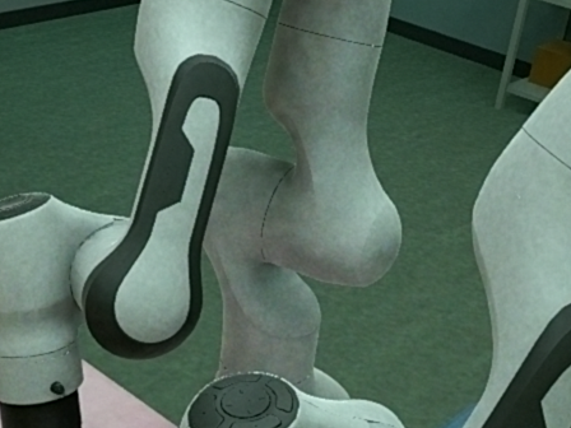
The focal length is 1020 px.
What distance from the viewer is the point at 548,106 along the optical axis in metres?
0.620

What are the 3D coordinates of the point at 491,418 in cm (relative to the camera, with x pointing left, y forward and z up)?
(-11.8, 58.5, -11.7)

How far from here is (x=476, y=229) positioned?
636 millimetres

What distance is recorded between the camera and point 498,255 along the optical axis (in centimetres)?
61.2

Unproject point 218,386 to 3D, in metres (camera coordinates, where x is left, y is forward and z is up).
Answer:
(0.044, 0.659, -0.112)

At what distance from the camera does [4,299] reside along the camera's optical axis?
872 millimetres

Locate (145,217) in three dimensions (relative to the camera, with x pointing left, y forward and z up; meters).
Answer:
(0.114, 0.831, -0.003)

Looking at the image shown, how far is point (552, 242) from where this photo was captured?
592mm

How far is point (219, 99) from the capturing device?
0.851 meters

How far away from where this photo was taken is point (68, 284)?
906 mm

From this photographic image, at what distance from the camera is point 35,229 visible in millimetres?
870

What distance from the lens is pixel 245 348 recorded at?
3.719ft
